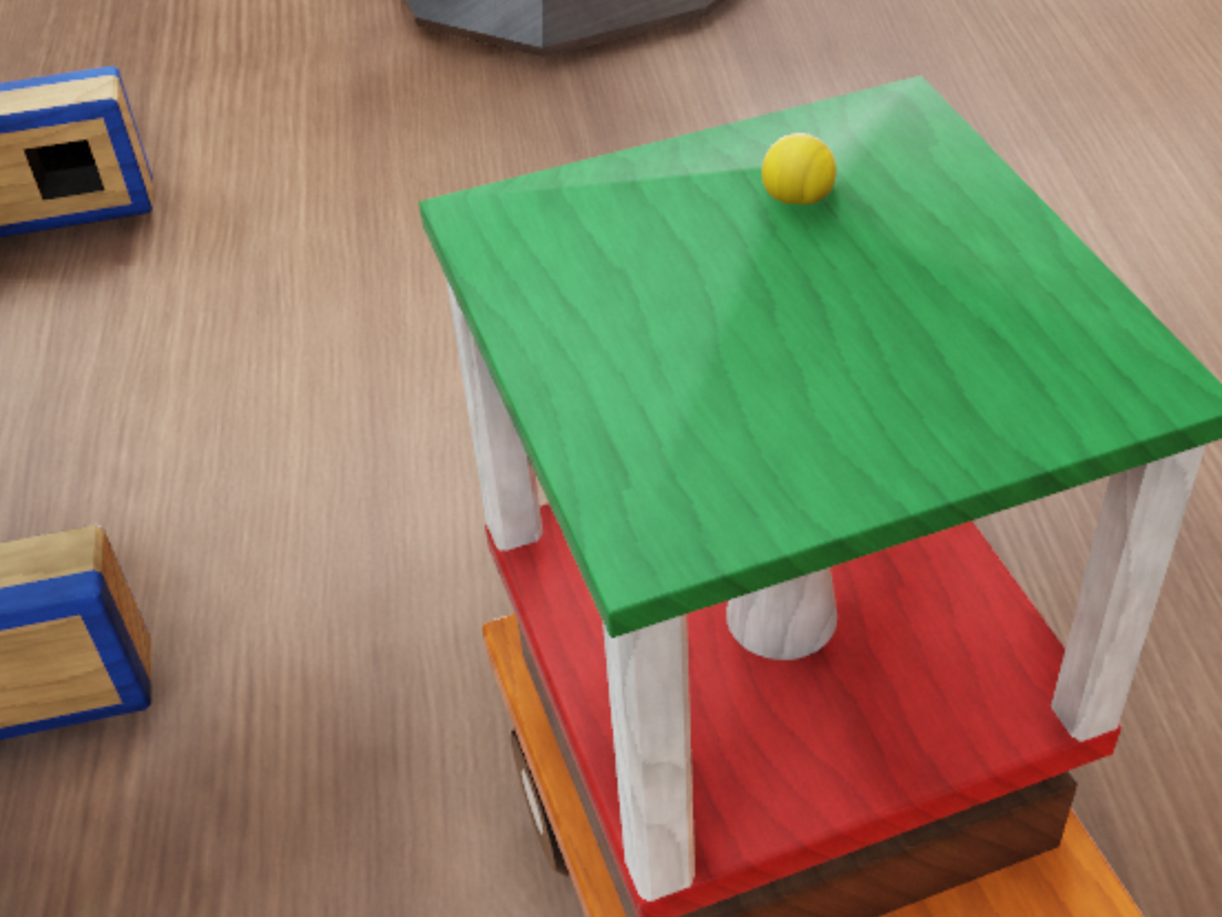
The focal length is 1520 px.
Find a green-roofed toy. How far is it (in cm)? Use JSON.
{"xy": [674, 364], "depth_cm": 13.6}
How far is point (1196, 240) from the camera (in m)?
0.334
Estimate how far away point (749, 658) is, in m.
0.184
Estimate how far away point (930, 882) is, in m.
0.188
